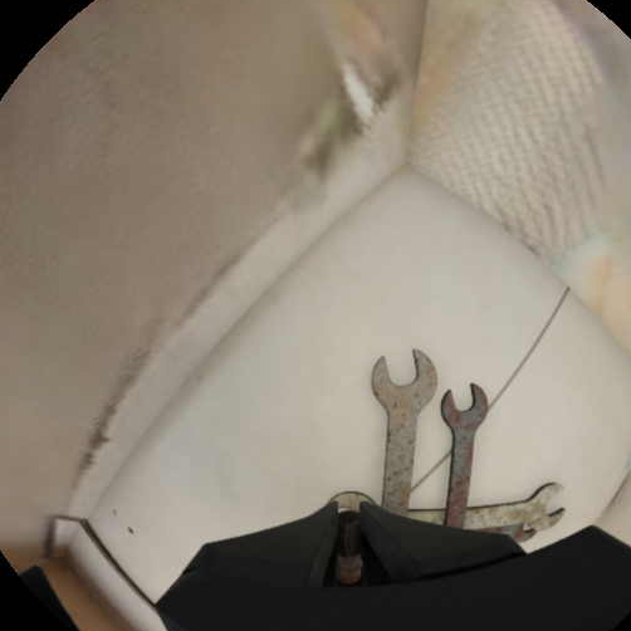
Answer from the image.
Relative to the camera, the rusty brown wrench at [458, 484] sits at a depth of 4 inches.
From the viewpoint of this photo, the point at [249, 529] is 5 inches away.
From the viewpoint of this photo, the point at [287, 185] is 4 inches away.
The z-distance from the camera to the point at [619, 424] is 3 inches.
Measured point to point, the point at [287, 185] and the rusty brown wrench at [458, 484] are 6 inches apart.
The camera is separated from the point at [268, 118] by 3 inches.
